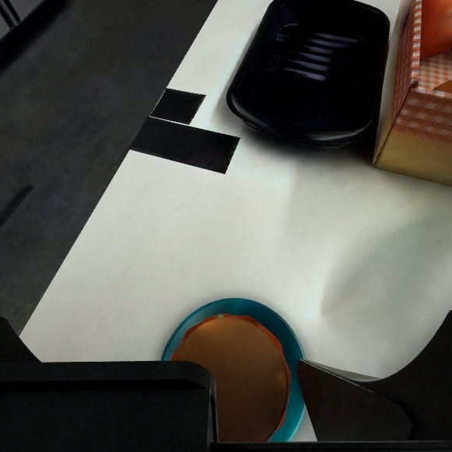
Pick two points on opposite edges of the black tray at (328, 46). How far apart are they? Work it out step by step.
Physical size: about 14.7 cm
Edges: (241, 62), (383, 79)
Size in the image = sqrt((383 - 241)^2 + (79 - 62)^2) = 143 px
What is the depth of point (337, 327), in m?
0.204
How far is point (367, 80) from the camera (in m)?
0.290
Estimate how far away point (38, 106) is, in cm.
141.8
